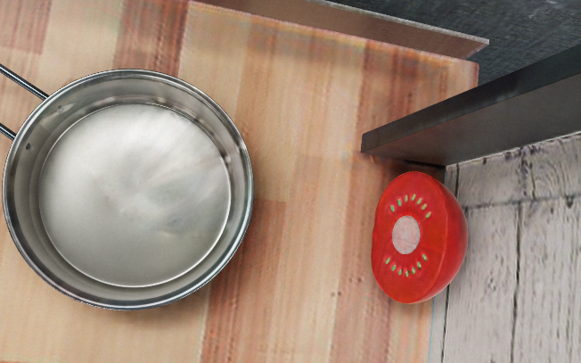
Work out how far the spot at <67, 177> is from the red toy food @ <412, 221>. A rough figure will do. 0.16 m
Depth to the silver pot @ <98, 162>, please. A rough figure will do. 0.25 m
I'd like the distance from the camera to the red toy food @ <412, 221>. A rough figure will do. 0.25 m
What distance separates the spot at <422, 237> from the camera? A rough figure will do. 0.24 m
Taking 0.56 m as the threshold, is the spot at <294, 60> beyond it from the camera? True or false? False
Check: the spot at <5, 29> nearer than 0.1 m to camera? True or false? False
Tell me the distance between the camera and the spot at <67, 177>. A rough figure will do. 0.24 m
